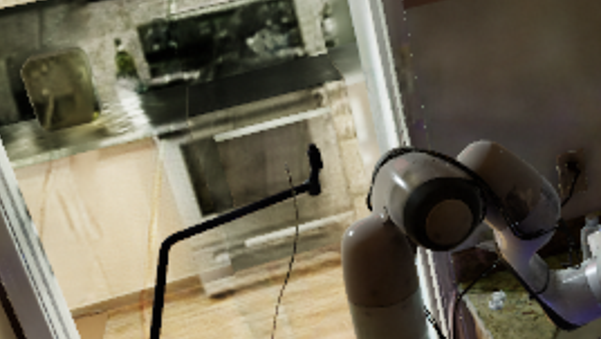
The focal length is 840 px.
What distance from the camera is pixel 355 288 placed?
1181 mm

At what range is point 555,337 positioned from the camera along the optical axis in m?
1.76

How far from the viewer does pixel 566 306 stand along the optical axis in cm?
133.4

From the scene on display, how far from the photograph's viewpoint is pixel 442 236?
109.4 centimetres

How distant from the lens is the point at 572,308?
1329mm

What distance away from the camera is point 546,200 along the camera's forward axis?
118.7cm

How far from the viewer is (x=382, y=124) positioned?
209.6 centimetres

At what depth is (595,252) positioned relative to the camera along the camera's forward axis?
52.87 inches

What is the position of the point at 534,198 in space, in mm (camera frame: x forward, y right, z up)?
(1176, 340, -43)

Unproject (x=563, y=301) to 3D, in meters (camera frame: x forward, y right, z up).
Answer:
(1.335, 0.435, -0.219)

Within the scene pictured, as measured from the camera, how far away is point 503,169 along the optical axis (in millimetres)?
1158
